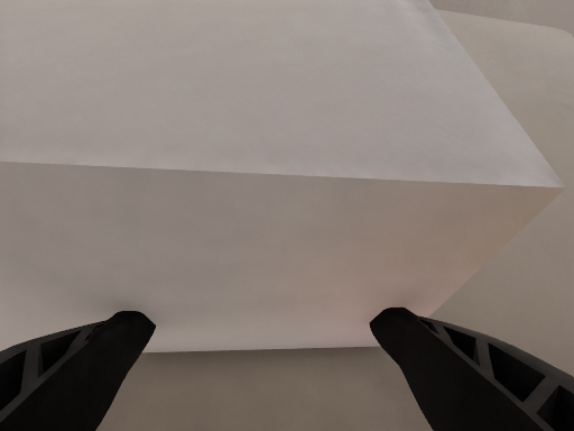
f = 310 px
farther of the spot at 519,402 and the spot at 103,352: the spot at 103,352
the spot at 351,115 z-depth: 2.8 in
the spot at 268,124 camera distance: 2.6 in
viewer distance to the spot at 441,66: 3.5 in
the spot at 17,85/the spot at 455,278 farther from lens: the spot at 455,278
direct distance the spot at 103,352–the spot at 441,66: 4.8 in
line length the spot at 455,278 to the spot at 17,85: 4.7 in
